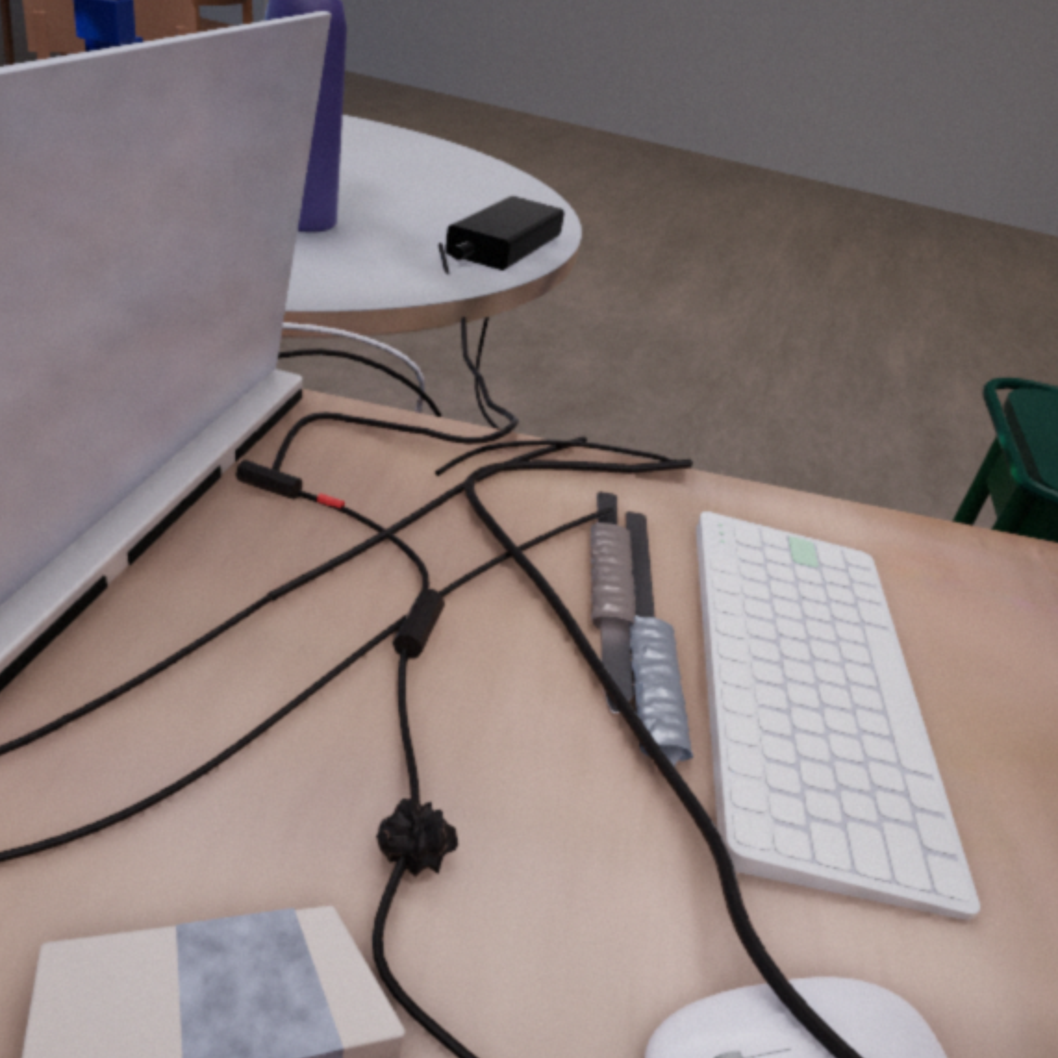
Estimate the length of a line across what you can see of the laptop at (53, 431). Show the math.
Physical size ~ 24.9 cm
Opposite edges: (53, 57), (53, 638)
Size in the image = 638 - 57 = 581 px
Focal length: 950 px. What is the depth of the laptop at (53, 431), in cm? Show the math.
Depth = focal length * physical size / size in the image = 950 * 24.9 / 581 = 40.7 cm
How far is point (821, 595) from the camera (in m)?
0.565
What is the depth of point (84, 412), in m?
0.443
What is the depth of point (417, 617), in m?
0.482
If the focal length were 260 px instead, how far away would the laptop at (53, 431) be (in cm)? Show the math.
Depth = focal length * physical size / size in the image = 260 * 24.9 / 581 = 11.1 cm
